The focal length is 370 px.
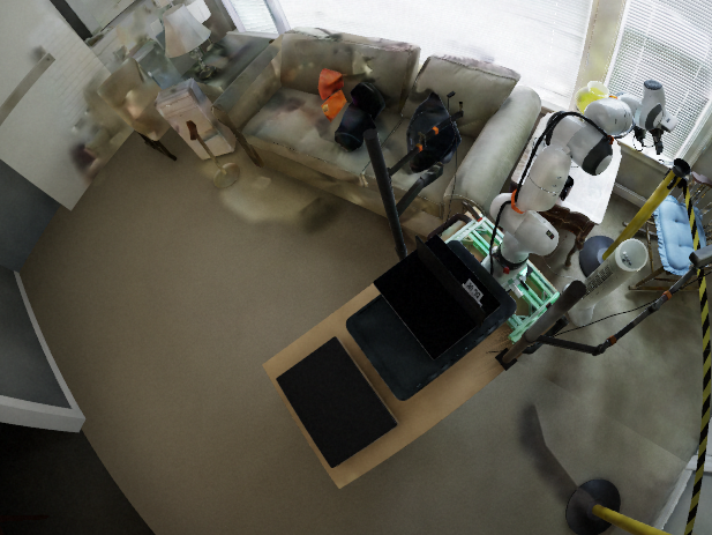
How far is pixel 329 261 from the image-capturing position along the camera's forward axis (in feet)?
8.070

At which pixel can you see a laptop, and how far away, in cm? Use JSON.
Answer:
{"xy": [437, 316], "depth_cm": 120.8}

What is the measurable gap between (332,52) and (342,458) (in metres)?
2.212

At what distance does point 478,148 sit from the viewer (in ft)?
5.689

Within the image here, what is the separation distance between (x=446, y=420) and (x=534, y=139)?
1.646m

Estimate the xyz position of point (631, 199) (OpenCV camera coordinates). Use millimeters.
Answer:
(1949, -479, 2095)

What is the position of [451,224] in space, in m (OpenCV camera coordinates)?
(0.415, -0.185, 1.567)

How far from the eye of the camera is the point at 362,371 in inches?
56.51

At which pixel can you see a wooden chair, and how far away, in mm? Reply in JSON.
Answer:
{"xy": [638, 287], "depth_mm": 1854}

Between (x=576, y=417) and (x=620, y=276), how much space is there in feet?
2.903

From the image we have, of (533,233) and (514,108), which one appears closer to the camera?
(533,233)

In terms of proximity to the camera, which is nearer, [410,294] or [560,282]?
[410,294]

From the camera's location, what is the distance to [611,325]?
1877 millimetres

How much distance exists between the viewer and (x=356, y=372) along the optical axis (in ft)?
4.425

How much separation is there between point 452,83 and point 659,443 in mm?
2421

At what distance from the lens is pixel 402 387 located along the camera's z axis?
1.188 meters

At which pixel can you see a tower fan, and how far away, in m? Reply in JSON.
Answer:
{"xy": [623, 258], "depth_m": 1.337}

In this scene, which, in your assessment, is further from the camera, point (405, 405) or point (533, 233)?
point (405, 405)

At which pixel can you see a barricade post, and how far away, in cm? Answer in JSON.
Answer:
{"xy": [589, 519], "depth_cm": 143.3}

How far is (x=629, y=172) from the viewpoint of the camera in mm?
1944

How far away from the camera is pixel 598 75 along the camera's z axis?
155.0 centimetres

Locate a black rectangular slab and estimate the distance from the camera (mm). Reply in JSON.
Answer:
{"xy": [347, 406], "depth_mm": 1305}
